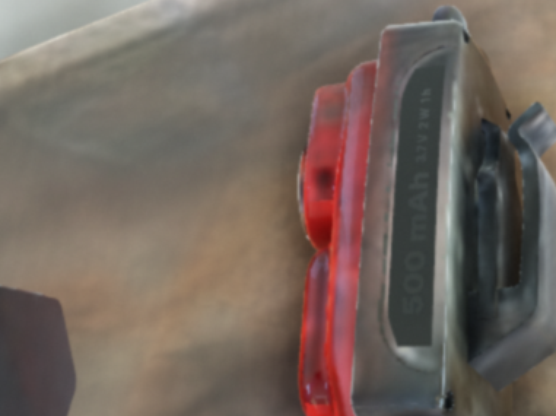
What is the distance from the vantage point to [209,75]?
7.27 inches

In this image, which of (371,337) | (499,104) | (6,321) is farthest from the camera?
(499,104)

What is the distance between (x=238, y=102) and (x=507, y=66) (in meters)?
0.051

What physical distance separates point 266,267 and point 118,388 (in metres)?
0.032

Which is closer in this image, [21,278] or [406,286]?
[406,286]

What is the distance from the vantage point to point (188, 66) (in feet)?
0.609

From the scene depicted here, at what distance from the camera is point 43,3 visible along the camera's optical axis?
0.179 meters

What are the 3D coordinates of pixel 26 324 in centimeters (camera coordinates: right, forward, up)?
(-2.2, 8.8, -1.0)

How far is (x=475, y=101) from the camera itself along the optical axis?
14.6cm

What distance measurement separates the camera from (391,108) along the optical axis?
141mm

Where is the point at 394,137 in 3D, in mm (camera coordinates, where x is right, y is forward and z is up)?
(17, 139, 10)

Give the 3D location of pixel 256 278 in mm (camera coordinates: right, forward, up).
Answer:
(-4, 170, -12)

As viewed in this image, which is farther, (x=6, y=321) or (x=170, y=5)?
(x=170, y=5)

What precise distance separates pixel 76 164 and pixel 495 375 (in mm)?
85

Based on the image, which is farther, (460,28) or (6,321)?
(460,28)

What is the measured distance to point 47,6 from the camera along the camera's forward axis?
0.593 feet

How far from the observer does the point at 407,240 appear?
0.131 metres

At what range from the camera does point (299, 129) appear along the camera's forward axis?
0.590ft

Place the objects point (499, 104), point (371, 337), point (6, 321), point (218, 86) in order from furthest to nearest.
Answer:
point (218, 86)
point (499, 104)
point (371, 337)
point (6, 321)

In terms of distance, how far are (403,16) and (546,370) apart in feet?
0.236

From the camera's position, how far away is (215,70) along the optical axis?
0.607 ft

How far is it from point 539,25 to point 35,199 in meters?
0.099

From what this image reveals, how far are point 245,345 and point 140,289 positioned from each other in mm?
21
